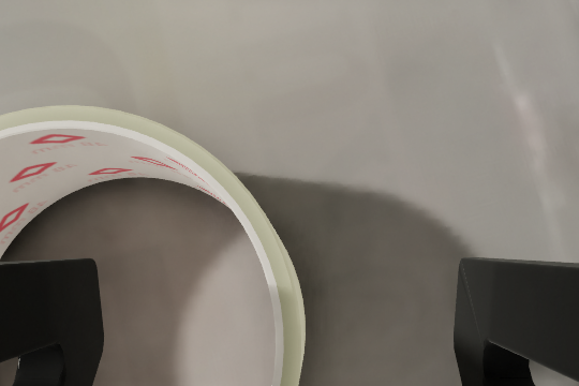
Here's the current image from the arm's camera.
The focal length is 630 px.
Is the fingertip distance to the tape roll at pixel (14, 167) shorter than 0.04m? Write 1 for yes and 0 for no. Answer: 0
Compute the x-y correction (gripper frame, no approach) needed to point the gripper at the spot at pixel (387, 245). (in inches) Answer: Shift 1.0in right and 0.7in down.
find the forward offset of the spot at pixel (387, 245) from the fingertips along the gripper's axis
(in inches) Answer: 2.5in along the approach axis.
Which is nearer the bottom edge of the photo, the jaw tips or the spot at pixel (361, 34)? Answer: The jaw tips are closer to the bottom edge than the spot at pixel (361, 34).
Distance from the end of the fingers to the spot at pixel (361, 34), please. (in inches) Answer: It's 3.8in.
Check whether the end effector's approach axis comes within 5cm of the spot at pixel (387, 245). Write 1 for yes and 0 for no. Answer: 1
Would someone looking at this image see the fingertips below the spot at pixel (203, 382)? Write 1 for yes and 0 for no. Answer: 0.
